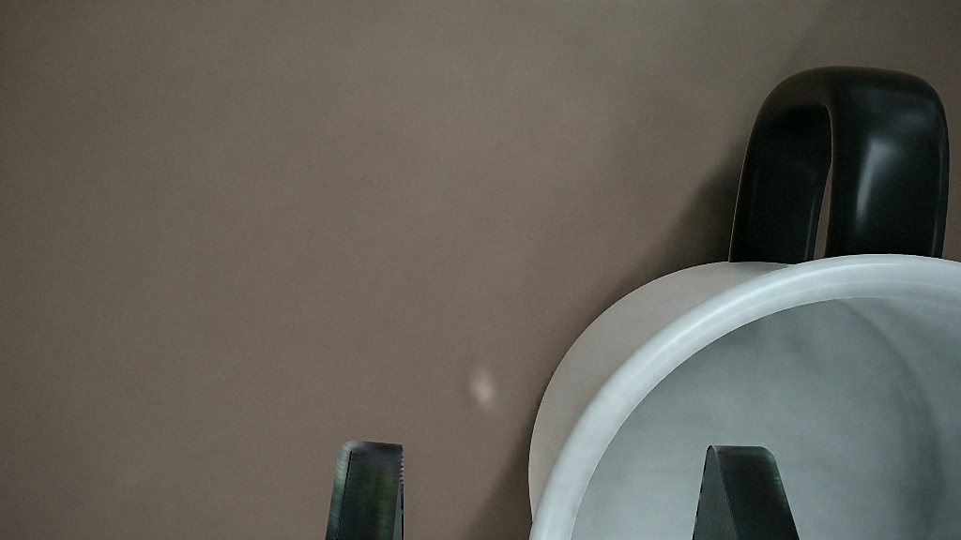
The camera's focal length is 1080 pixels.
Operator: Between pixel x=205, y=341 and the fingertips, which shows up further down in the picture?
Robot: The fingertips
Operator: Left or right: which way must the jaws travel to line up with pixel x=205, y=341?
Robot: Left
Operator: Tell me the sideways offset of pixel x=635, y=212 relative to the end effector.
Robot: Right 2.3cm
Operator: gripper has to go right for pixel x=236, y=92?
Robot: No
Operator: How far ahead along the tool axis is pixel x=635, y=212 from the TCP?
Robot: ~10.3cm
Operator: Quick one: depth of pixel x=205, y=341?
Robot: ~23.3cm
